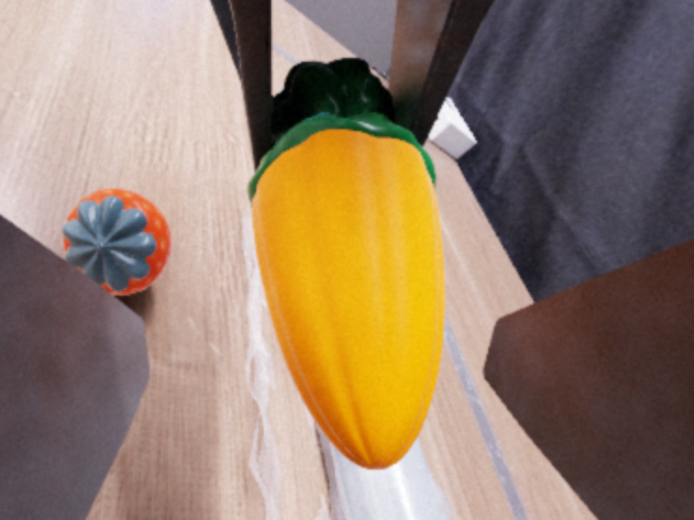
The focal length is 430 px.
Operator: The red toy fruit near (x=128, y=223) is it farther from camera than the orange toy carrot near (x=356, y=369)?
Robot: yep
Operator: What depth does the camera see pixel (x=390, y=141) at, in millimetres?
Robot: about 84 millimetres
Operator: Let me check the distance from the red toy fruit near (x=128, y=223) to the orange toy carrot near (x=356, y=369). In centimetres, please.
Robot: about 13.6 centimetres
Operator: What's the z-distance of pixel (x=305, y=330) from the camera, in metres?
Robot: about 0.067 metres
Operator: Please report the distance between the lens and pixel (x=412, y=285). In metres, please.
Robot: about 0.069 metres
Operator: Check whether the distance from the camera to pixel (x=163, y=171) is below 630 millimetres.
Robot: yep
